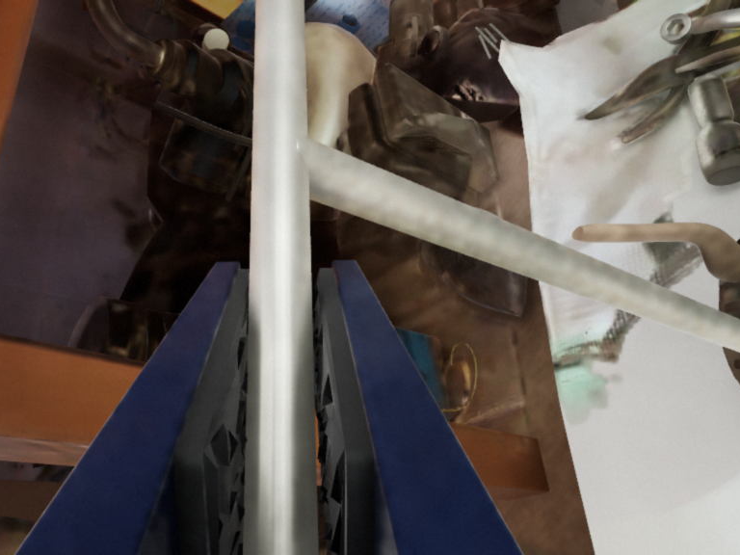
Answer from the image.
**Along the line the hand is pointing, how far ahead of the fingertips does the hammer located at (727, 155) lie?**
315 mm

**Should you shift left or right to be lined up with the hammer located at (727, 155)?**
right

